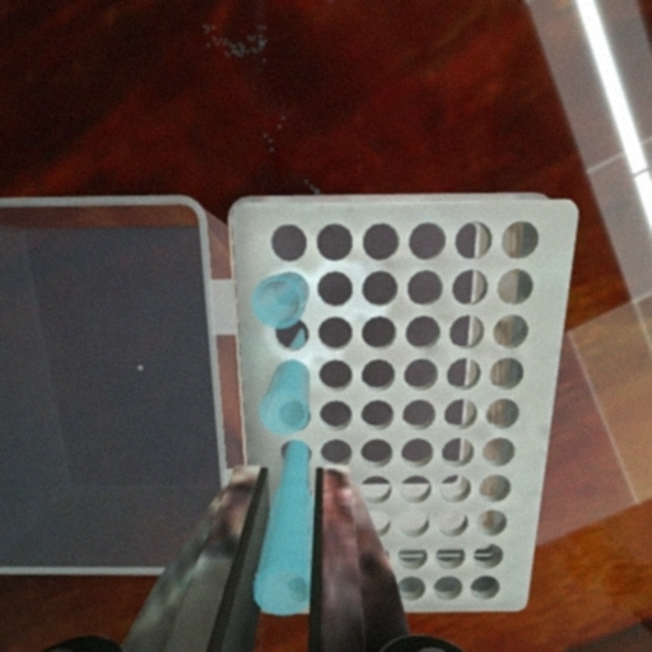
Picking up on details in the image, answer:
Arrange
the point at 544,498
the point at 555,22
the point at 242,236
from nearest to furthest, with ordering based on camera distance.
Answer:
the point at 242,236 < the point at 555,22 < the point at 544,498

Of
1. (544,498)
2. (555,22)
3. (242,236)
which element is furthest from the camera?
(544,498)

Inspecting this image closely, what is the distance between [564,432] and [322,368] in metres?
0.108

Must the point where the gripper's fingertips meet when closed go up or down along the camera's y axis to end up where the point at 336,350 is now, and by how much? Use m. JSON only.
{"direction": "up", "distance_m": 0.031}

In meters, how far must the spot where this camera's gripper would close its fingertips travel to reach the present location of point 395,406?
0.034

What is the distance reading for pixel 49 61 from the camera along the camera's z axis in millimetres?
124

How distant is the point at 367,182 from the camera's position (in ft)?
0.435

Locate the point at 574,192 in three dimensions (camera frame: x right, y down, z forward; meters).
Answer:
(0.093, -0.049, 0.133)

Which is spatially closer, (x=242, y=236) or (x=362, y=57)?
(x=242, y=236)

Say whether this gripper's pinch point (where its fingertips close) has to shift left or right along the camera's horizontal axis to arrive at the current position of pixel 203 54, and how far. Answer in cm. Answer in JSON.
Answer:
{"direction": "left", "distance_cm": 3.6}

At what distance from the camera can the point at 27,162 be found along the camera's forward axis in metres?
0.131

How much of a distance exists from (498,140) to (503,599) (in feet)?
0.484

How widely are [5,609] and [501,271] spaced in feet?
0.862

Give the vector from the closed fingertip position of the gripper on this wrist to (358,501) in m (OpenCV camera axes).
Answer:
(0.012, -0.007, -0.009)

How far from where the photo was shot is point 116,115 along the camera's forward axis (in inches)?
5.03

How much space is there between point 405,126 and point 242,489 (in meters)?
0.127

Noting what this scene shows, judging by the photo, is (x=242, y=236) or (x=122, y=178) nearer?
(x=242, y=236)

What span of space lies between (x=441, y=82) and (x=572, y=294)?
0.094 metres

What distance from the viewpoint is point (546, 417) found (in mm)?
90

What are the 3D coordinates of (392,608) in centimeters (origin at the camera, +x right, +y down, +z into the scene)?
(0.8, 3.5, 4.4)

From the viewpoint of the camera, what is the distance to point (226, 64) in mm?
124

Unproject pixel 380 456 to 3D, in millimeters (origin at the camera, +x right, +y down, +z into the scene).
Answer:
(23, 56, 154)

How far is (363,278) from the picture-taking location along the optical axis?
0.270 ft

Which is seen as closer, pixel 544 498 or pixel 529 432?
pixel 529 432

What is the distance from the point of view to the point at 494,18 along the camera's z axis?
12.1 centimetres

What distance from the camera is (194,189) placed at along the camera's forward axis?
0.437 ft

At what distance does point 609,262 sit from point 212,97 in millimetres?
160
